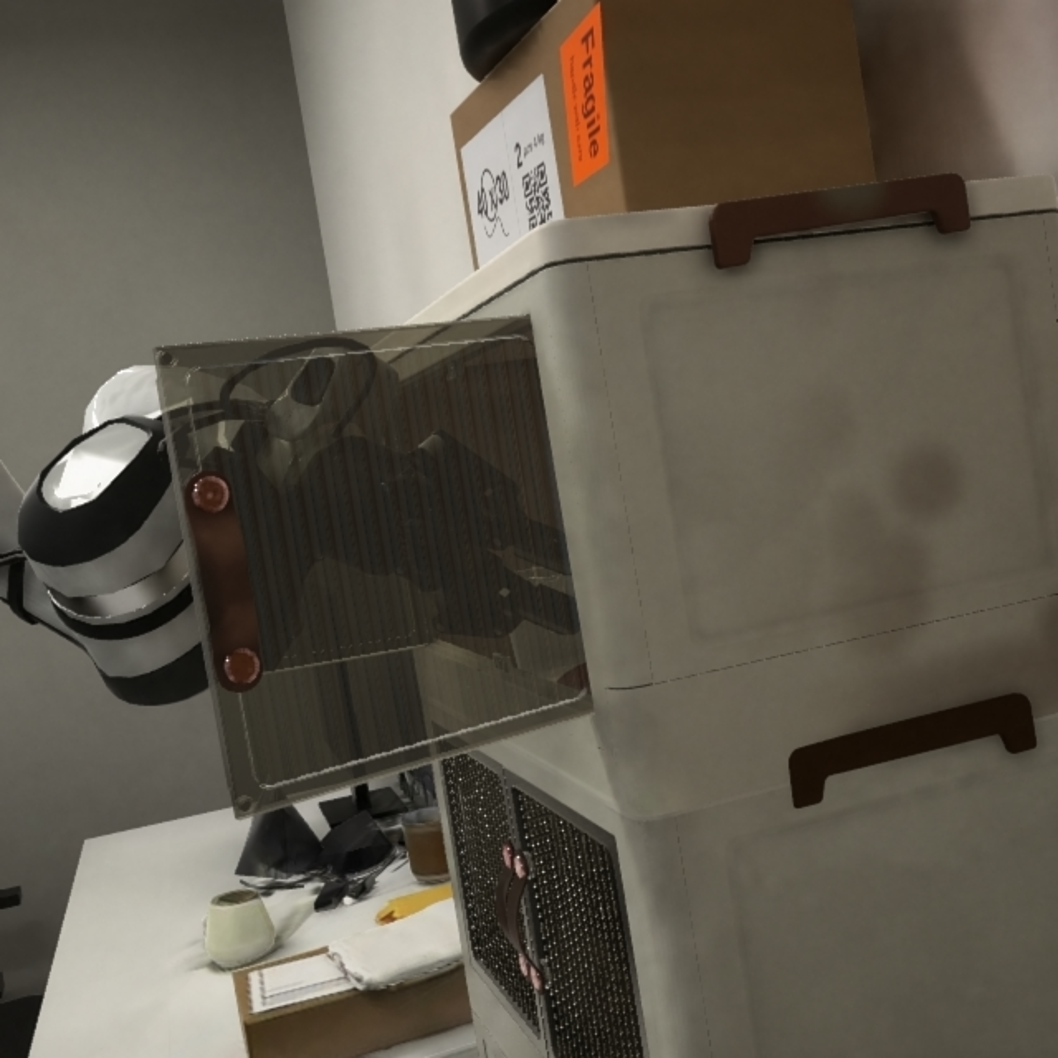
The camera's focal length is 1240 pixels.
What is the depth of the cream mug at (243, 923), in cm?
191.5
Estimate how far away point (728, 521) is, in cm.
60.1
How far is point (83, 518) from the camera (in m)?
0.686
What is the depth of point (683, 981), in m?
0.591
